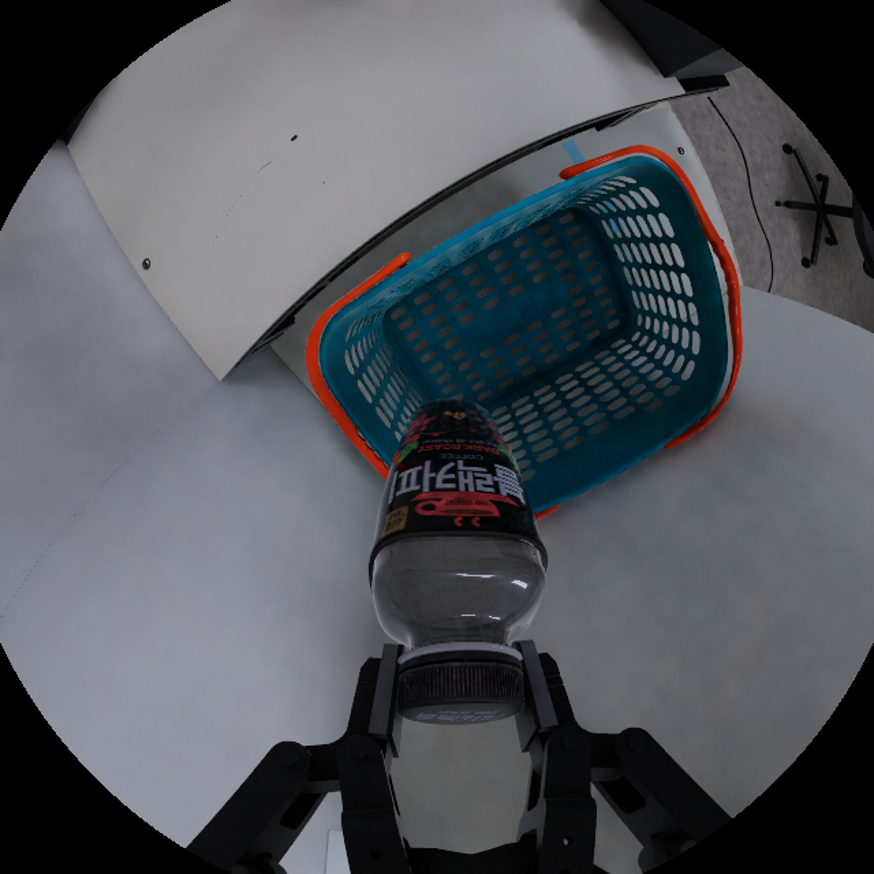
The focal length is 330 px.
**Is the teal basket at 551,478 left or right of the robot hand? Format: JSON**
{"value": "right"}

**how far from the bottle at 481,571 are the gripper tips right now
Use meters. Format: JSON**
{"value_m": 0.042}

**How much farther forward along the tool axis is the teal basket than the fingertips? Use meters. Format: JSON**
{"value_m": 0.232}

